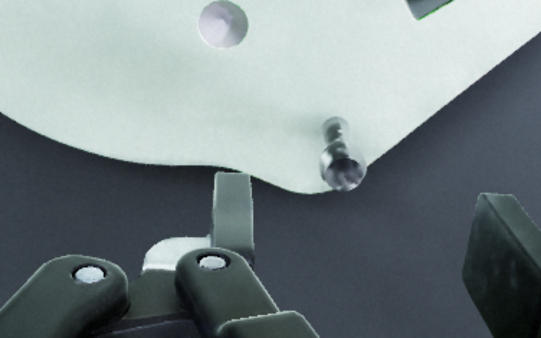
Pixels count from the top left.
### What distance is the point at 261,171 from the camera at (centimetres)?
23.0 centimeters

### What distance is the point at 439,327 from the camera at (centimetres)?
29.0 centimeters

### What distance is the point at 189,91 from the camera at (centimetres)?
21.6 centimeters

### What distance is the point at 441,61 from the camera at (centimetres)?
21.4 centimeters

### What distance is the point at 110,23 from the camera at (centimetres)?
20.6 centimeters

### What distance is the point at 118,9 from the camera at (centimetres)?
20.4 centimeters

